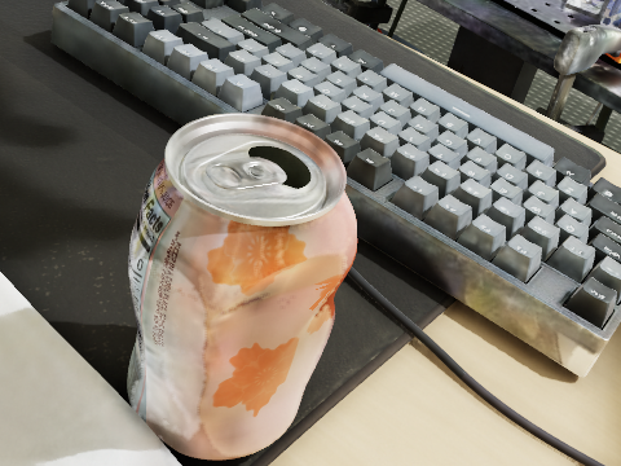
Q: Please report the distance between the lens and the black cable seen at 452,364. Answer in centimeters.
A: about 35.2 cm
Q: How far is the orange soda can seen at 206,216 from the black cable seen at 452,364? Answer in centimeters.
A: about 17.1 cm
Q: Which one is deeper in the image, point 527,43 or the orange soda can seen at 206,216?
A: point 527,43
Q: Which one is closer to the lens, point 267,16 or point 478,445, in this image?
A: point 478,445
Q: Please report the distance between the lens and point 359,373. Answer in centimeters.
A: about 34.0 cm
Q: I need to know which is nearer the camera, point 413,56 or point 612,289.
A: point 612,289
Q: Using depth, how far is point 347,110 from point 612,289? Answer in centimeters.
A: about 16.8 cm
Q: What's the z-distance of point 347,110 from the camera? Answer in centimeters.
A: about 44.2 cm
